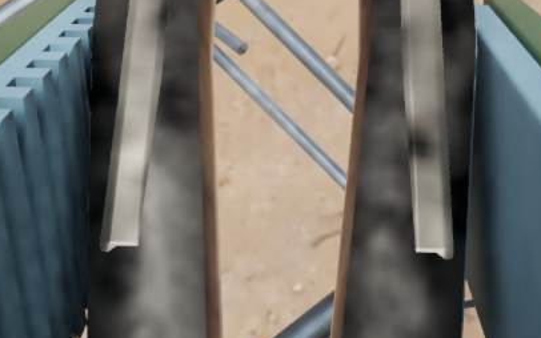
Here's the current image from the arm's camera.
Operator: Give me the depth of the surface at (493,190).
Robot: ~2.4 inches.
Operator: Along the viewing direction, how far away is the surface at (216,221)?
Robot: ~2.5 inches.
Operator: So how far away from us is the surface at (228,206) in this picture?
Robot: ~18.1 inches.
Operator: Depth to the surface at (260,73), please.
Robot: ~19.2 inches.
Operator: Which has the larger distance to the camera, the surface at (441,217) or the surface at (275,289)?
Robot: The surface at (275,289).
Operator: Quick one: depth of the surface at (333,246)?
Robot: ~17.6 inches.
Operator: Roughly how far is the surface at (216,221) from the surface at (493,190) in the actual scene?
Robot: ~0.9 inches.
